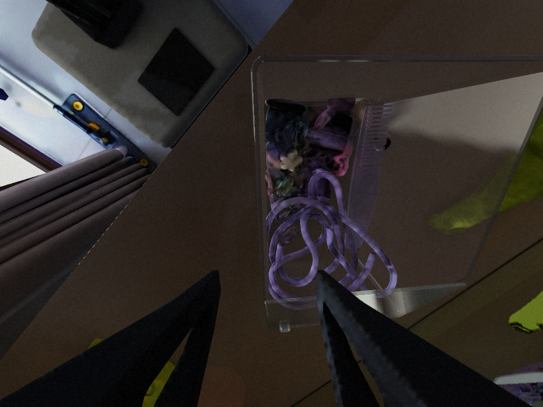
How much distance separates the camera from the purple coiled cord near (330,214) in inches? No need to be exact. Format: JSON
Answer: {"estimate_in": 7}
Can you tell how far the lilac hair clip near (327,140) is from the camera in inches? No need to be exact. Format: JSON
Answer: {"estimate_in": 7}
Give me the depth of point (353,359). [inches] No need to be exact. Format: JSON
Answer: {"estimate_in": 3}
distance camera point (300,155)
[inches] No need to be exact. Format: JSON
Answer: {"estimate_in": 7}
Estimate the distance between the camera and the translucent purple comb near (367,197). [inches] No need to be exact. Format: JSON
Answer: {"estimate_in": 8}
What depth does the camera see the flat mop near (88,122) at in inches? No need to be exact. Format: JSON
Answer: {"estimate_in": 34}
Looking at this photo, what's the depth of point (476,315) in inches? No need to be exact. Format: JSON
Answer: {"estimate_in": 11}
